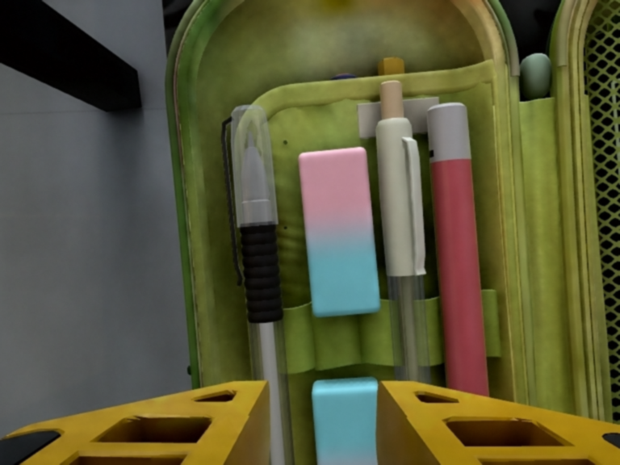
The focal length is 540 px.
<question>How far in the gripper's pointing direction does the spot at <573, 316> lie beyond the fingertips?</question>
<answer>roughly 57 mm</answer>
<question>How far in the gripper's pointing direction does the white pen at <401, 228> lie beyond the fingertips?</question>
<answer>roughly 70 mm</answer>
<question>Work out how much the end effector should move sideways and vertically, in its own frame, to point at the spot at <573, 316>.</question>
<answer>right by 70 mm, then down by 13 mm</answer>
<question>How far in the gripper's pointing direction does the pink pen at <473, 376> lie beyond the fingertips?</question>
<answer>roughly 55 mm</answer>
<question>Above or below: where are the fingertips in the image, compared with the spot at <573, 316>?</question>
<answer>below</answer>
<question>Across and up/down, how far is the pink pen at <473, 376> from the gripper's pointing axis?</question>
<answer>right by 44 mm, then down by 31 mm</answer>
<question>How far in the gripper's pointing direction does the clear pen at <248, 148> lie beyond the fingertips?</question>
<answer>roughly 78 mm</answer>
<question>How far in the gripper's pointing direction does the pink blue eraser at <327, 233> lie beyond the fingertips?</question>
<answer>roughly 70 mm</answer>
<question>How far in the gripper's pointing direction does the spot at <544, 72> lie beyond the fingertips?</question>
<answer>roughly 81 mm</answer>
